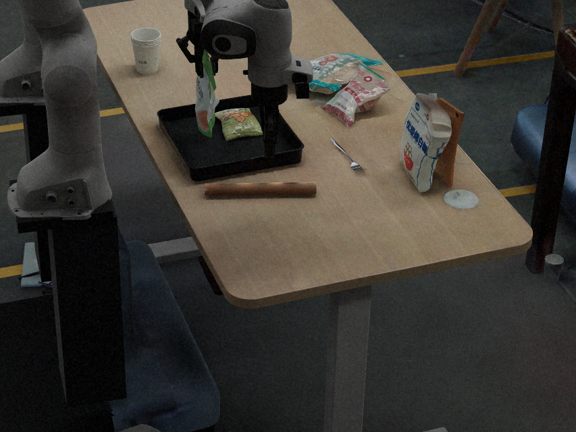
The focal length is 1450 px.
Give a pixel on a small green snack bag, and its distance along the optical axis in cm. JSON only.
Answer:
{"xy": [239, 124], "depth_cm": 340.6}

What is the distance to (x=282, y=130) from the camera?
3.413m

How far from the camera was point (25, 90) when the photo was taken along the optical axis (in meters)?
3.461

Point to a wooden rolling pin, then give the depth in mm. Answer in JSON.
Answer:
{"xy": [209, 190], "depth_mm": 3186}

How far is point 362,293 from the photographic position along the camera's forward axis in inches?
127.08

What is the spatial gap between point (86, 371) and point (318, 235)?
2.196 ft

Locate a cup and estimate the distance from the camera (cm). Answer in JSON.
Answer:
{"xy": [152, 32], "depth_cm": 365.4}

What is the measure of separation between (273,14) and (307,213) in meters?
0.517

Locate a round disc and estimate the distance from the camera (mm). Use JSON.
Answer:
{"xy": [470, 200], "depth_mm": 3206}

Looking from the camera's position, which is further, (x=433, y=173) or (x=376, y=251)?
(x=433, y=173)

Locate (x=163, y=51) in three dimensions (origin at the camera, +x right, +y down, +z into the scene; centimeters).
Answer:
(-32.2, -42.6, 376.1)

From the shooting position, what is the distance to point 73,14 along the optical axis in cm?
288.9

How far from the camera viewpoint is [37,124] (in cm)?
352.8

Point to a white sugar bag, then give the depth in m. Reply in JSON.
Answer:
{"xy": [428, 127], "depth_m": 3.178}

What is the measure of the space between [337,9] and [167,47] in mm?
511

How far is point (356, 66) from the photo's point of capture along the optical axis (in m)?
3.598

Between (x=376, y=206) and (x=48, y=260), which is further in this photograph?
(x=48, y=260)

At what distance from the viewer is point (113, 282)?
3.225 metres

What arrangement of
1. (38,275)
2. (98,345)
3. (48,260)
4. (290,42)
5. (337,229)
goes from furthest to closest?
(38,275) → (48,260) → (98,345) → (337,229) → (290,42)

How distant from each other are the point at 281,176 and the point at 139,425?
67.2 cm

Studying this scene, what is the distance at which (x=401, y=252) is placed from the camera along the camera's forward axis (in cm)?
304.1

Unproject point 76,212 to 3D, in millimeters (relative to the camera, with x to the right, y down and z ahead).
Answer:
(-450, -6, 3092)
